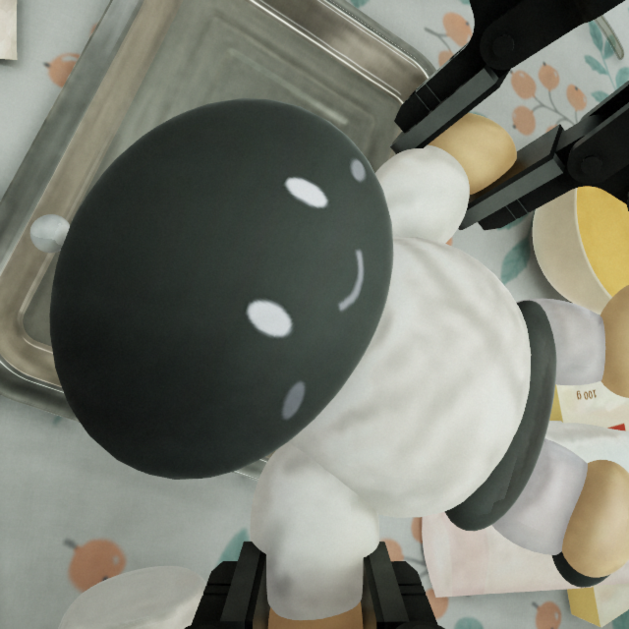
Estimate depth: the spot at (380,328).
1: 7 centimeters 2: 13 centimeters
2: 13 centimeters
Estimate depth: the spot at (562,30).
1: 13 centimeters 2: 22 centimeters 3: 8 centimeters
1: 13 centimeters
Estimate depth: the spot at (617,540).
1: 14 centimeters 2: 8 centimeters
1: 14 centimeters
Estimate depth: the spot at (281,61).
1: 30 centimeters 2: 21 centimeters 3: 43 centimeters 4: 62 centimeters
1: 30 centimeters
